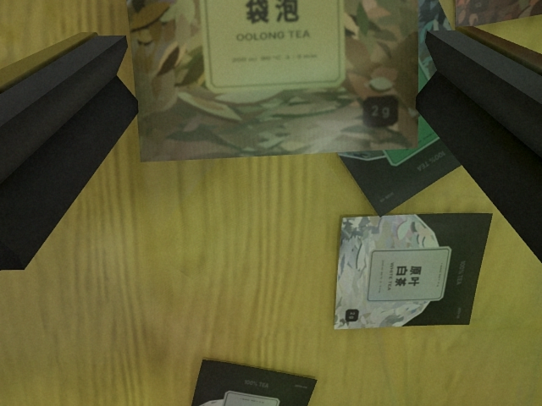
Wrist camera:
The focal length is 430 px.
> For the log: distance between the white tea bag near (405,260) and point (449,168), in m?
0.059
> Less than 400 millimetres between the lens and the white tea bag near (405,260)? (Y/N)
Y
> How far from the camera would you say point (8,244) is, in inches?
2.4
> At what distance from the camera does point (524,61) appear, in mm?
80
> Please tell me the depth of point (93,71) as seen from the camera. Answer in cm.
8.9
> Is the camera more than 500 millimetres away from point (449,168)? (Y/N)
N
